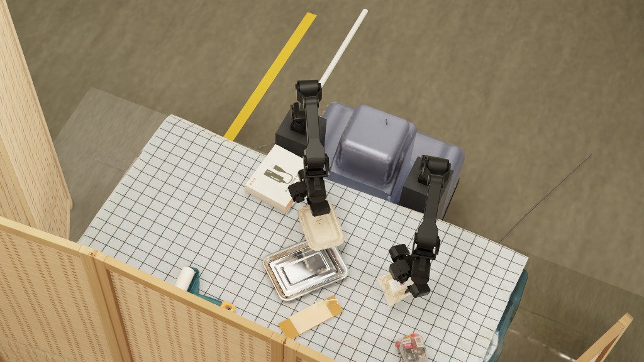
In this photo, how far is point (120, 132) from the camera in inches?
183.25

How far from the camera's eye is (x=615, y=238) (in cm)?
449.0

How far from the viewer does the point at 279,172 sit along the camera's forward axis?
365.6 centimetres

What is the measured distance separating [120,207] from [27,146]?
384mm

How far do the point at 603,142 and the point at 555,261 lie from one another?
67.9 centimetres

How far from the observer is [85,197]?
447.1cm

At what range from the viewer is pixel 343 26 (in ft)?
16.546

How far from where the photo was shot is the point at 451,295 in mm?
3482

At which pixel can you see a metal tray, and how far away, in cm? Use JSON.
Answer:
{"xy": [283, 266], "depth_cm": 350.7}

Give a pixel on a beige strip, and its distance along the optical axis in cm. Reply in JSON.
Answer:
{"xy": [323, 308], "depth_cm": 342.9}

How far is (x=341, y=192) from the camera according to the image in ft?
12.057

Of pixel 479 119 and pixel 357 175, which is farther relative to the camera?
pixel 479 119

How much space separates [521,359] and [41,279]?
2.178 m

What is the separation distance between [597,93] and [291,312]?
2191 millimetres

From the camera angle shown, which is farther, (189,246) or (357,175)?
(357,175)

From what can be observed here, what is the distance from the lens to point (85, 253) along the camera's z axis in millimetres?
2406

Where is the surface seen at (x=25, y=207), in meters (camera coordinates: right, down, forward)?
(-0.987, 0.089, 3.500)

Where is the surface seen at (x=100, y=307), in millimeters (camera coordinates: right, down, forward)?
(-557, 318, 2649)
